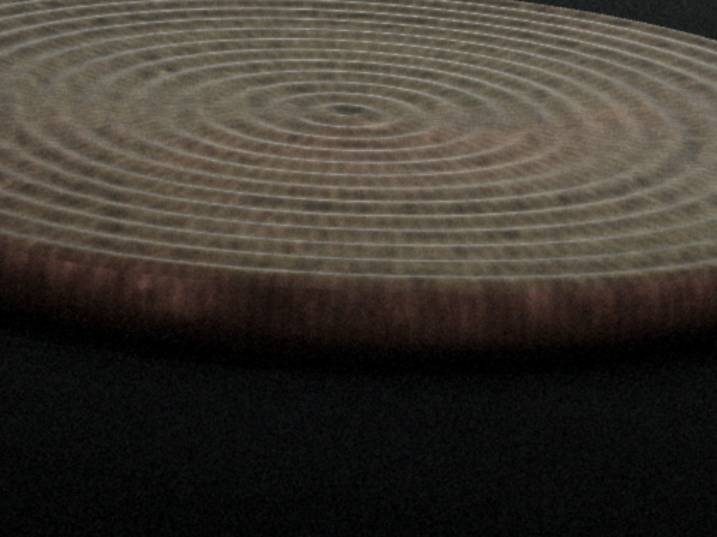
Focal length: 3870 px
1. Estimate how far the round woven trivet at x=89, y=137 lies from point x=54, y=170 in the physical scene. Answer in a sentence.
In the real scene, point x=54, y=170 and the round woven trivet at x=89, y=137 are separated by 1.7 centimetres, point to point.
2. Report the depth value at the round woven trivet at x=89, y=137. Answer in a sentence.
Measured from the camera, the round woven trivet at x=89, y=137 is 51.3 centimetres away.
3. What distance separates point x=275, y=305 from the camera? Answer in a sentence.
The camera depth at point x=275, y=305 is 45.7 centimetres.
